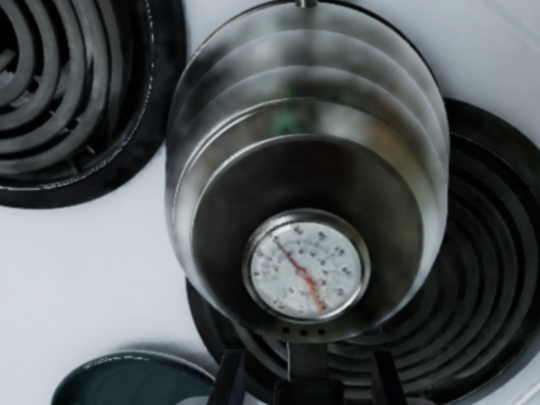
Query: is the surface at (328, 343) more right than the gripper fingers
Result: yep
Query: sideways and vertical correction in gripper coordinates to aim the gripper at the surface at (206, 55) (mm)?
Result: 42 millimetres to the left; 124 millimetres up
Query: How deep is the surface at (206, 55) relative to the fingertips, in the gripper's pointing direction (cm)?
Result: 3.9 centimetres
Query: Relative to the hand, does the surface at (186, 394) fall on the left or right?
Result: left
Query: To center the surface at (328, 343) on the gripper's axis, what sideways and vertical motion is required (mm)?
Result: 13 millimetres to the right; 47 millimetres down
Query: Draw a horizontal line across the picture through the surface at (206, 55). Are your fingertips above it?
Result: nope
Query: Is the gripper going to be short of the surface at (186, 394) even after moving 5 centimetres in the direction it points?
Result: yep
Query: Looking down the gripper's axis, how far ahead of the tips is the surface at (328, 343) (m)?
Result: 0.091 metres
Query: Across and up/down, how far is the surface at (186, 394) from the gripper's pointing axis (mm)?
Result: 88 millimetres to the left; 96 millimetres down
